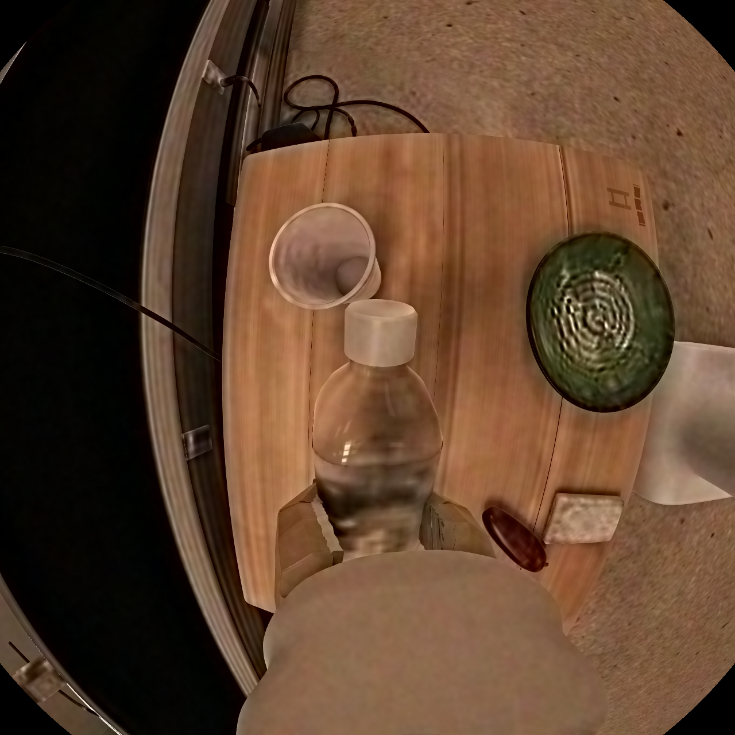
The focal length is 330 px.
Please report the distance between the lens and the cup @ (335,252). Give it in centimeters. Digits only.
35.7
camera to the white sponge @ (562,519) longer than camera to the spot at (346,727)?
yes
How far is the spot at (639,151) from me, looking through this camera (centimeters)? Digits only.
59.7
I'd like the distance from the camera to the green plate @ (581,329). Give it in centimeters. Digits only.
32.0
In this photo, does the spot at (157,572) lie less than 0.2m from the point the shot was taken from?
no
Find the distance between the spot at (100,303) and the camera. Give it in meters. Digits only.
0.453
